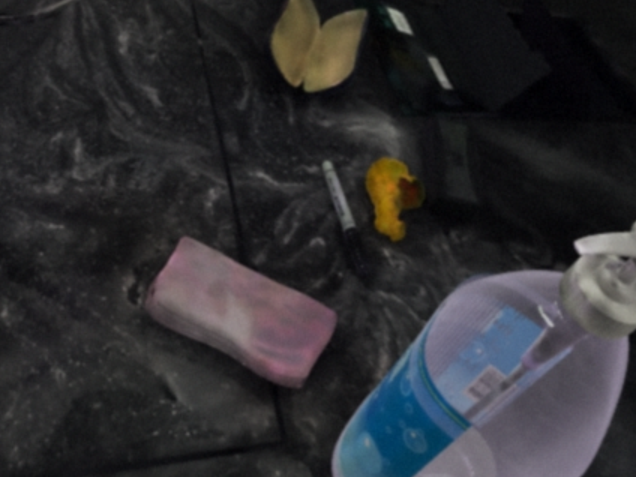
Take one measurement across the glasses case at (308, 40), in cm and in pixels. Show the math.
Real size ≈ 10.0 cm
Edges: (271, 26), (358, 61)
Size in the image = sqrt((358 - 271)^2 + (61 - 26)^2) = 94 px
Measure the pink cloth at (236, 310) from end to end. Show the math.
Real size ≈ 13.7 cm
Edges: (161, 271), (319, 354)
Size in the image = sqrt((319 - 161)^2 + (354 - 271)^2) = 178 px
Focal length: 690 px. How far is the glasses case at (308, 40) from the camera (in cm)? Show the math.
Depth = focal length * real size / size in the image = 690 * 10.0 / 94 = 73.4 cm
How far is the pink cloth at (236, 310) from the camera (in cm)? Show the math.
Depth = focal length * real size / size in the image = 690 * 13.7 / 178 = 53.1 cm
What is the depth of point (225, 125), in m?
0.700
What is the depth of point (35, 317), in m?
0.519
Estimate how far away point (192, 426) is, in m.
0.500
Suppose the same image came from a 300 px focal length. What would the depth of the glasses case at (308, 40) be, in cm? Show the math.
Depth = focal length * real size / size in the image = 300 * 10.0 / 94 = 31.9 cm
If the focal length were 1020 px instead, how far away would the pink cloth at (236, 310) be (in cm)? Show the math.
Depth = focal length * real size / size in the image = 1020 * 13.7 / 178 = 78.5 cm
